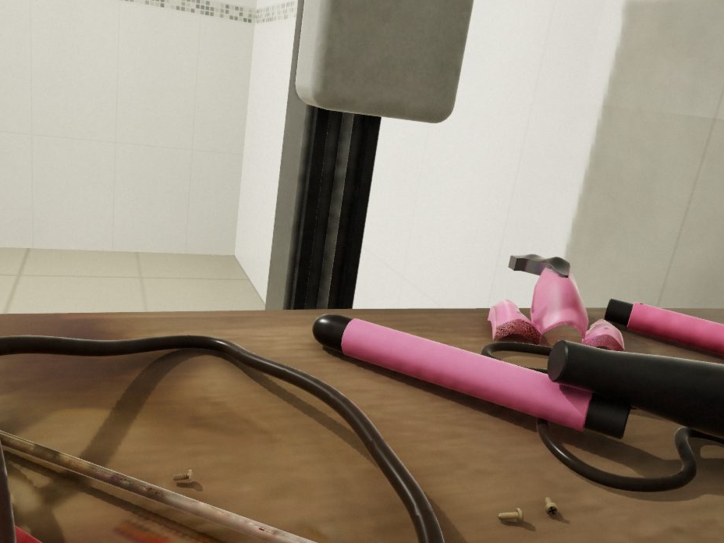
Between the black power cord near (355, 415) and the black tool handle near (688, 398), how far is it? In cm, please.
13.7 cm

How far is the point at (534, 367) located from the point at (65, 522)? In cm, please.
24.0 cm

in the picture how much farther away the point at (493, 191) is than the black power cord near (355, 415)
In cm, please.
85.5 cm

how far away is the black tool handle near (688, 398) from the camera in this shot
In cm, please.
24.9 cm

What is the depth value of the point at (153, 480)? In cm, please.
20.0 cm

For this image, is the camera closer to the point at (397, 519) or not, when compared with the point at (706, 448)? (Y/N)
Y

